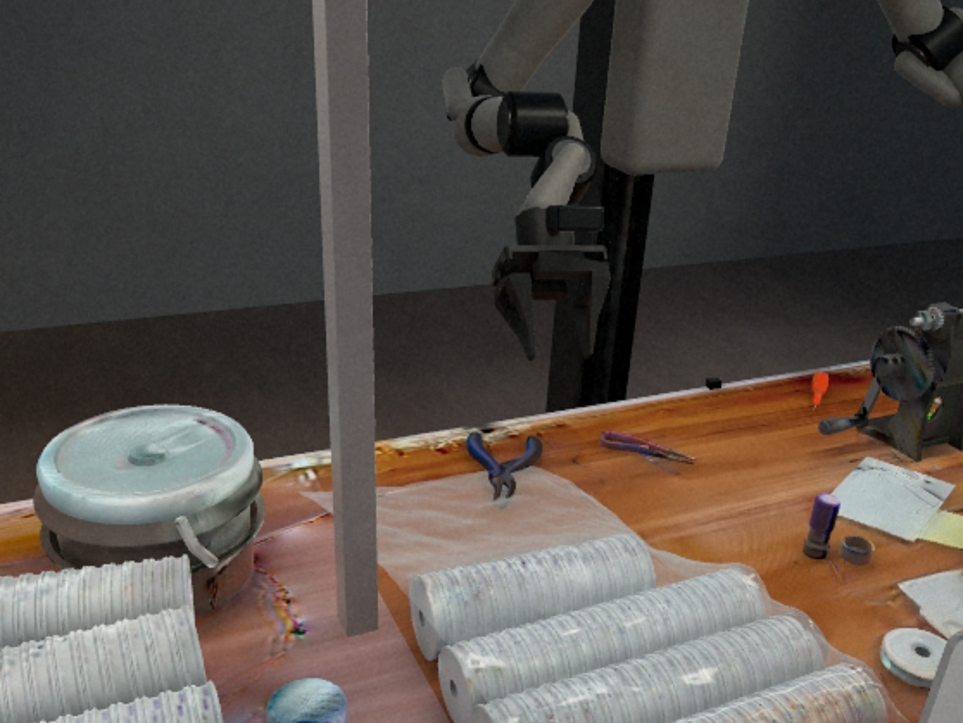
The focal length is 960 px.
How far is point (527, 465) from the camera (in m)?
0.920
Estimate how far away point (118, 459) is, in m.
0.689
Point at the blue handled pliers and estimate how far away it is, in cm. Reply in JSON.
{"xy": [482, 454], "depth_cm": 92.3}
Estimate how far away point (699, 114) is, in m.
1.318
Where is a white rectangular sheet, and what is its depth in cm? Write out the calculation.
Location: (886, 509)
Opposite edges: (843, 481), (934, 514)
Size in the image = sqrt((934 - 843)^2 + (514 - 481)^2) = 97 px
True size ≈ 8.8 cm
Depth = focal length * true size / size in the image = 960 * 8.8 / 97 = 87.1 cm
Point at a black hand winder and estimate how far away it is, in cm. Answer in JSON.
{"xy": [953, 349], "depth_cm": 93.6}
